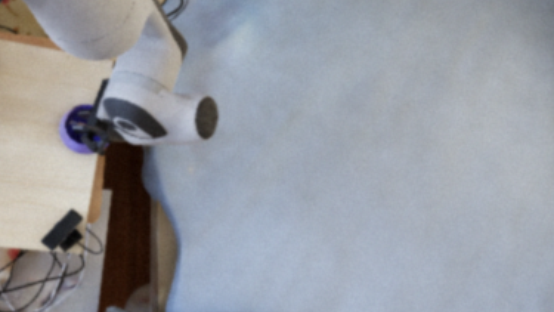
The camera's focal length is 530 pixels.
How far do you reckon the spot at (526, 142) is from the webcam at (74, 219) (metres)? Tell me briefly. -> My estimate is 1.49 meters.
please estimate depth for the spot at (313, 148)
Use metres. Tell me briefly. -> 1.53 meters or so.
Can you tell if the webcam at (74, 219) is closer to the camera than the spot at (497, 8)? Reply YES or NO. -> YES.
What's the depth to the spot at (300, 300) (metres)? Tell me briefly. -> That's 1.40 meters.
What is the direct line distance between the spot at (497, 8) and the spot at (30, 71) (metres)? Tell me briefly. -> I'd say 1.60 meters.
